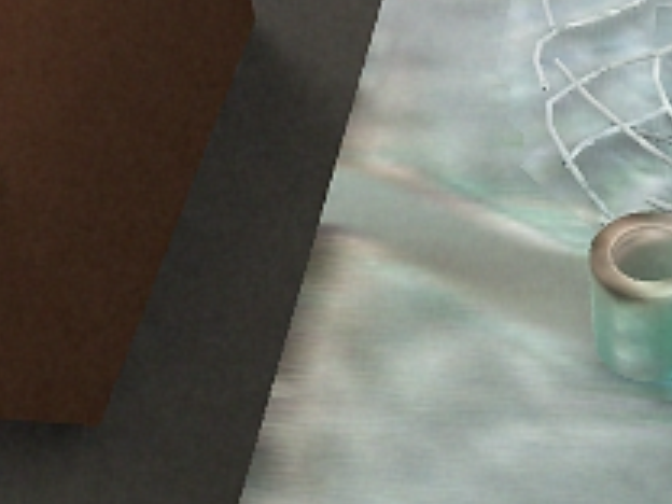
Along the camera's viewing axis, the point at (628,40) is 90.7 cm out.
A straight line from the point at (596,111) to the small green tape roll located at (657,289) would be 18.4 cm long.
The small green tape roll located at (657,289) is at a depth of 70.5 cm.
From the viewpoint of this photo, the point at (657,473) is 70.9 cm away.
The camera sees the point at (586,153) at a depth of 84.6 cm.
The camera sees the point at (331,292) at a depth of 81.0 cm.
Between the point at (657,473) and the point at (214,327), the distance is 114.8 cm.
